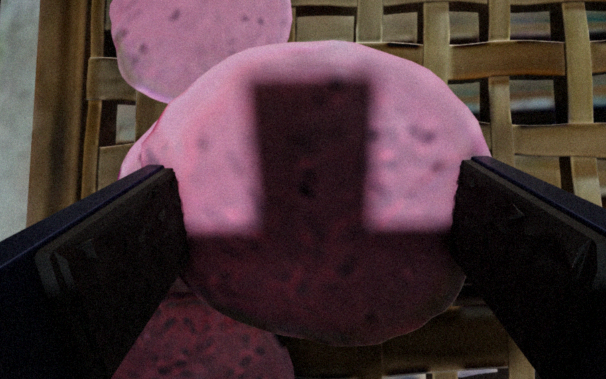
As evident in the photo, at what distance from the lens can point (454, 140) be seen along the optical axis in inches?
2.74

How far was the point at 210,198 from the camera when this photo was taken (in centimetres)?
7.6

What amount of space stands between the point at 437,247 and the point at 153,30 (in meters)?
0.144

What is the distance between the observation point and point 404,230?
7.8 centimetres

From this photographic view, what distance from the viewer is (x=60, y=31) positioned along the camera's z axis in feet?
0.452

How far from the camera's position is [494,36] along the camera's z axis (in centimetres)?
14.3

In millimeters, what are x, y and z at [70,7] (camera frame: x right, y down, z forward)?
(-103, -81, 139)

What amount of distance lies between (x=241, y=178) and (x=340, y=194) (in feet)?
0.079

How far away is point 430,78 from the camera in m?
0.064

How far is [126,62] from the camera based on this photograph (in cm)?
13.6

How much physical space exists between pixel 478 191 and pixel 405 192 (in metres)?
0.016

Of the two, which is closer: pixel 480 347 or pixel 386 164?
pixel 386 164

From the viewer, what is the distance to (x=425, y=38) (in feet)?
0.467

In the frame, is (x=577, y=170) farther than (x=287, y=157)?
Yes

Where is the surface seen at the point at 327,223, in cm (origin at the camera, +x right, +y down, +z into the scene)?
(0.6, 0.8, 7.7)

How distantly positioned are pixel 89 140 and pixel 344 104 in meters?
0.129
